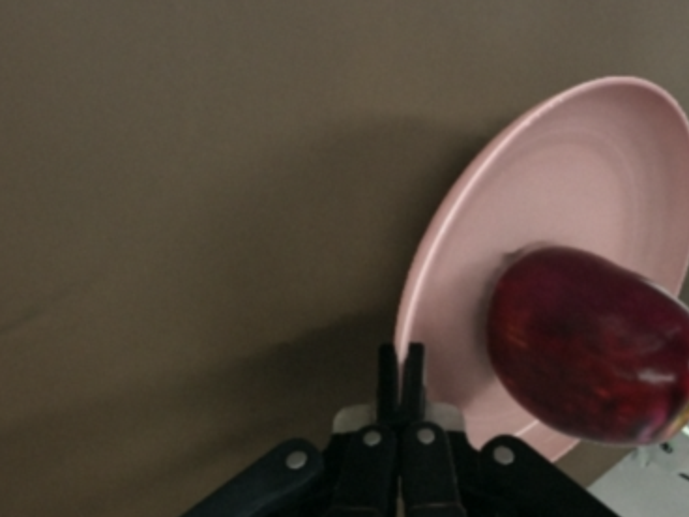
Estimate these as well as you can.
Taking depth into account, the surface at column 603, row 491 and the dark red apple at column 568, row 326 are 130.2 centimetres apart.
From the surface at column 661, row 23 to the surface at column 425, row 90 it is 20.3 centimetres.
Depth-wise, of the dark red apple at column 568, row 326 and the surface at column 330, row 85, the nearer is the dark red apple at column 568, row 326.
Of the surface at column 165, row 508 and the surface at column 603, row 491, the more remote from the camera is the surface at column 603, row 491.
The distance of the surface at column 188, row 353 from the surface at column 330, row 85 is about 12.3 centimetres.
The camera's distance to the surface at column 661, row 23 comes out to 24.5 centimetres.
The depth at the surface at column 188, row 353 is 18.9 centimetres.
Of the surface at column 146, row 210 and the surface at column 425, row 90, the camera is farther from the surface at column 425, row 90.
